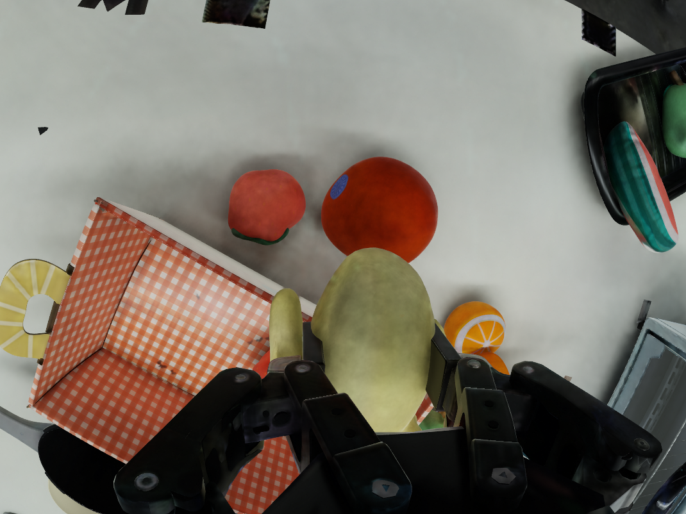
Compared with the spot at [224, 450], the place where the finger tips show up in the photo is higher.
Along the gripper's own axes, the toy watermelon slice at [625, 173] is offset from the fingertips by 27 cm right, 9 cm up and 14 cm forward.
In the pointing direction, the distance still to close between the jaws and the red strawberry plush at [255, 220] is 13 cm.
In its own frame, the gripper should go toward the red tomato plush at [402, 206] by 4 cm right and 5 cm up.
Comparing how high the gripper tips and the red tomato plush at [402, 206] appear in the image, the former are lower.
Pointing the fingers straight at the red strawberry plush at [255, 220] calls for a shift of 6 cm left and 3 cm up.
